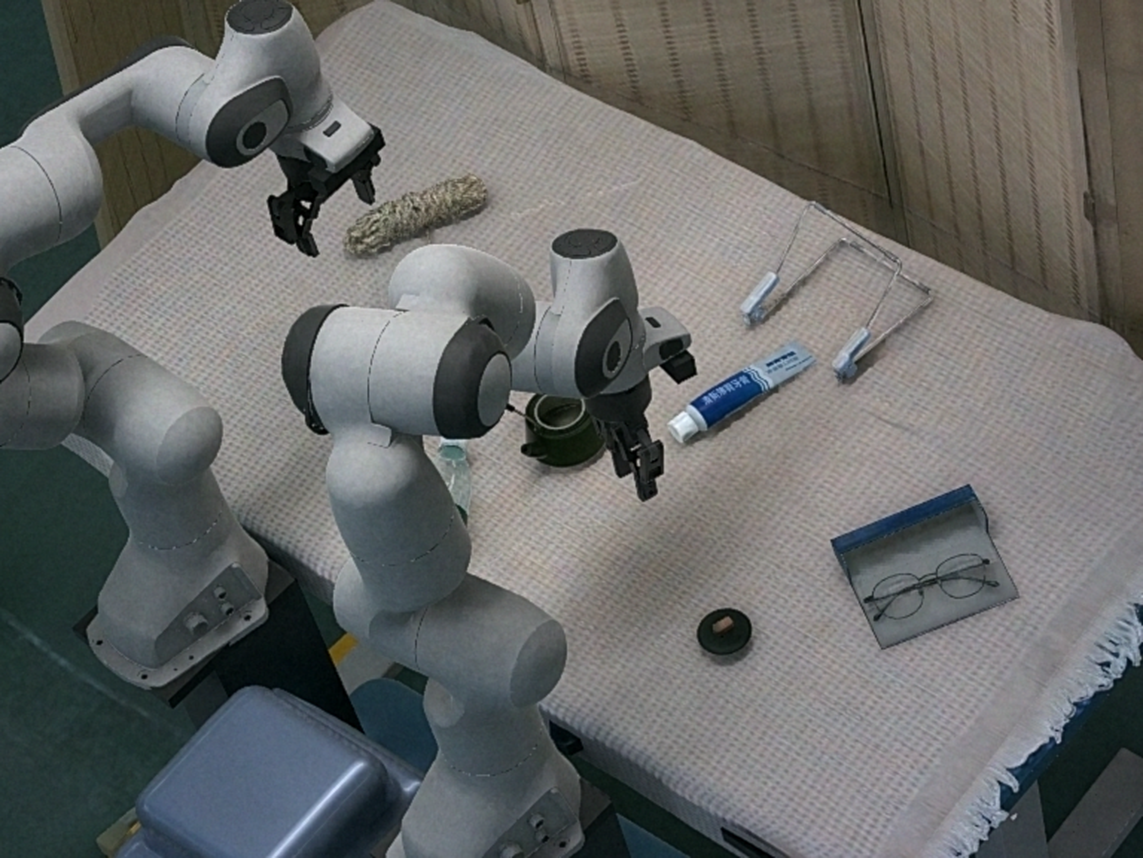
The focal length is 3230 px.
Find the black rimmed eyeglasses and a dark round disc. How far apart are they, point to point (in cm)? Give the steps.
Black rimmed eyeglasses: at (901, 601), depth ~ 351.3 cm
Dark round disc: at (731, 629), depth ~ 352.5 cm
Offset across the image ~ 18.7 cm
Depth offset = 352.5 - 351.3 = 1.2 cm
Distance = sqrt(offset across the image**2 + depth offset**2) = sqrt(18.7**2 + 1.2**2) = 18.7 cm
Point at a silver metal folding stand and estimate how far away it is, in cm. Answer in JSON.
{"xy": [850, 353], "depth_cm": 371.0}
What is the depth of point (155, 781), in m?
3.539
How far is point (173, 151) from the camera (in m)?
4.958
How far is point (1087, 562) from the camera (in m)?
3.513
